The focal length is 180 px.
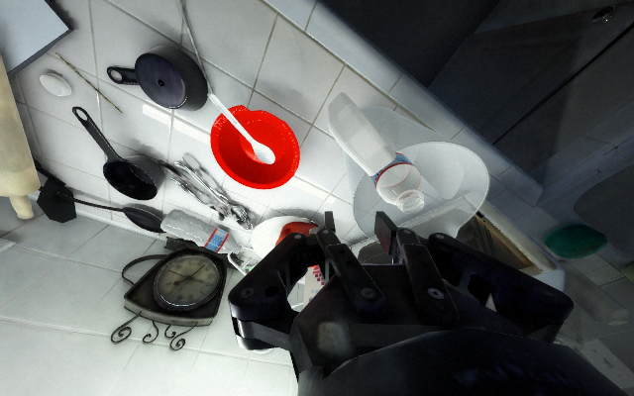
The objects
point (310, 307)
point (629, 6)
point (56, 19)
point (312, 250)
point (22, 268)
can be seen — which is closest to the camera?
point (310, 307)

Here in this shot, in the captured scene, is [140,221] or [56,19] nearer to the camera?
[56,19]

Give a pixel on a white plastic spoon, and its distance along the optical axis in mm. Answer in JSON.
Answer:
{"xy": [262, 154], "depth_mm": 361}

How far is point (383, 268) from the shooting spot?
9.3 cm

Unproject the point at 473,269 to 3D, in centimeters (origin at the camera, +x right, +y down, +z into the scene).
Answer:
(8.2, 3.8, 9.6)

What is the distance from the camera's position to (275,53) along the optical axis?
27.6 cm

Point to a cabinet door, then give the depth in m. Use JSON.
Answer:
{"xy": [528, 53], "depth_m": 0.573}

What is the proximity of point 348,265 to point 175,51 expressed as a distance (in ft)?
1.23

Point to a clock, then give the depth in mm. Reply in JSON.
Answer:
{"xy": [179, 283], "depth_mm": 421}

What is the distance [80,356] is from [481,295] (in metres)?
0.60

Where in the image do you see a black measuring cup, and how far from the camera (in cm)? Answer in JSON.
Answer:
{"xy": [137, 176], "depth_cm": 40.1}

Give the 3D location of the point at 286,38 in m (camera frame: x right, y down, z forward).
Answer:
(-0.044, -0.231, 0.266)

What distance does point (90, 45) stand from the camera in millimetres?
273

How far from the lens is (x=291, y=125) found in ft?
1.11

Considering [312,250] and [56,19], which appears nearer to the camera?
[312,250]

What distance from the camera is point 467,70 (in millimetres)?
781

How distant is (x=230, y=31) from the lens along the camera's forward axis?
0.859ft

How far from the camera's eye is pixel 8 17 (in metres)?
0.25

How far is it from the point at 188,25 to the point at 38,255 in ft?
1.80

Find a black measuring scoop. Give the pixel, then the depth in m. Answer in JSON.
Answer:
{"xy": [185, 87], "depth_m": 0.269}

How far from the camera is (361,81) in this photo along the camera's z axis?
0.972 feet

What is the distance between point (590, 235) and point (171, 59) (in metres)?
0.91
